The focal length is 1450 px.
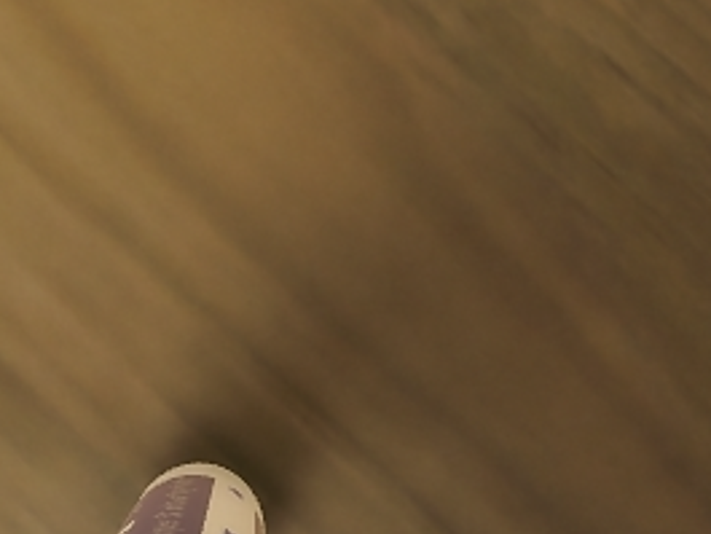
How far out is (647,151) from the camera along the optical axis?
7.89 inches

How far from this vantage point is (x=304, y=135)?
0.197 meters

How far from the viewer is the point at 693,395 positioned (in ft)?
0.655

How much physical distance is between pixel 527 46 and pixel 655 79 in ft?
0.059

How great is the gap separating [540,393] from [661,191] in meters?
0.032

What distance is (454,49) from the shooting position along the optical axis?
19.9 cm

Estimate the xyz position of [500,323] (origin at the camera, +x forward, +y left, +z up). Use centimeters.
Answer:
(19.8, -1.9, -0.8)

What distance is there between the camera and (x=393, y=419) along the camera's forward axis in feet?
0.645

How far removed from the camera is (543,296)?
0.652 ft

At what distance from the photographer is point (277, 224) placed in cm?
19.6

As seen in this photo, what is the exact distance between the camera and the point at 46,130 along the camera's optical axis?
0.195 metres

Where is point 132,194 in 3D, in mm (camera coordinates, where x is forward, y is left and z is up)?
(195, 30, 10)

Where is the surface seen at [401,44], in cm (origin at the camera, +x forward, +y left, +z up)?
(19.8, -0.6, 3.0)

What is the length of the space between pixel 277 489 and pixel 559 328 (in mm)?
44

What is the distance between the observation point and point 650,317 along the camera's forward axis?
0.199m
